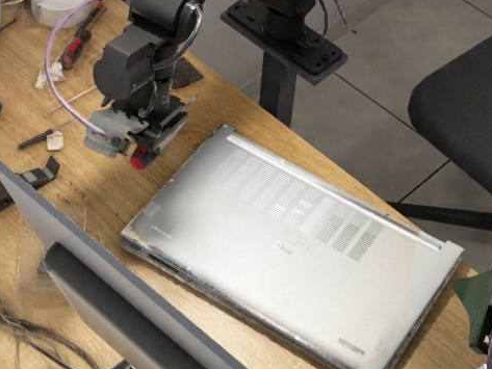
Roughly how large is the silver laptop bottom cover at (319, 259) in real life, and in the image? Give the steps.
True size ≈ 39.3 cm
Endpoints: (175, 173), (417, 318)
Size in the image = √((417 - 175)² + (318 - 173)²) = 282 px
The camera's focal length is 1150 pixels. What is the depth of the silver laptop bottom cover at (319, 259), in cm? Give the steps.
Depth = focal length · true size / size in the image = 1150 · 39.3 / 282 = 160.3 cm
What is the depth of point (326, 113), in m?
2.759
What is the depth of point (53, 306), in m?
1.548
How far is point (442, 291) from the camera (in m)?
1.552
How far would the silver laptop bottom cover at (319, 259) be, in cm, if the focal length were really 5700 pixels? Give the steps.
Depth = focal length · true size / size in the image = 5700 · 39.3 / 282 = 794.4 cm
